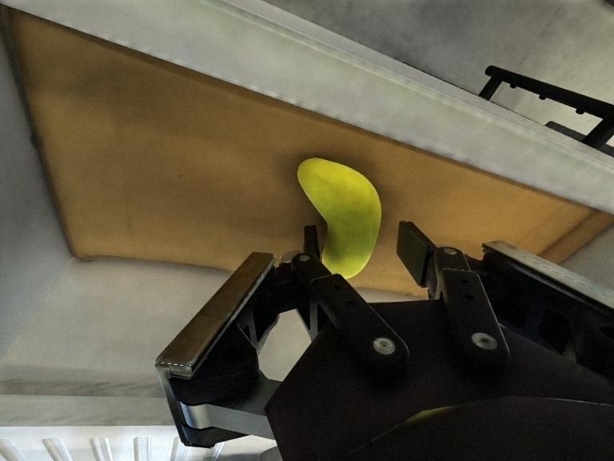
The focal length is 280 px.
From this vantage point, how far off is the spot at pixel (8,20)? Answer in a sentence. Its depth is about 10.0 cm.
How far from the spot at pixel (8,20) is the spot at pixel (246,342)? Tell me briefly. Estimated: 13.9 cm.
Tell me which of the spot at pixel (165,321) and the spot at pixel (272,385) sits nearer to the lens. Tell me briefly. The spot at pixel (272,385), by the look of it.
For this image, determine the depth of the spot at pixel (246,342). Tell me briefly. 7.8 cm.
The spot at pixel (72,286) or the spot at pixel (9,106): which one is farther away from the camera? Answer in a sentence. The spot at pixel (72,286) sits farther back.
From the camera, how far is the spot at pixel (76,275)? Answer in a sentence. The spot at pixel (76,275) sits about 17.4 cm away.
